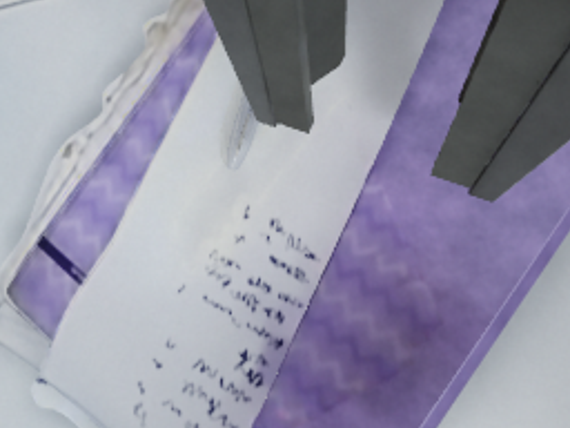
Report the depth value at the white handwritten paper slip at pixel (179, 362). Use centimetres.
~18.4 centimetres
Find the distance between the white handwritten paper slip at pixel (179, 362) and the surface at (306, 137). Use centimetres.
~9.4 centimetres
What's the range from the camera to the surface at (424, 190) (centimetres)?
~18.0 centimetres
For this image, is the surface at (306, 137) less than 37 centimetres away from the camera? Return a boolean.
true
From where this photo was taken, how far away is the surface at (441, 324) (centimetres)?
~17.6 centimetres
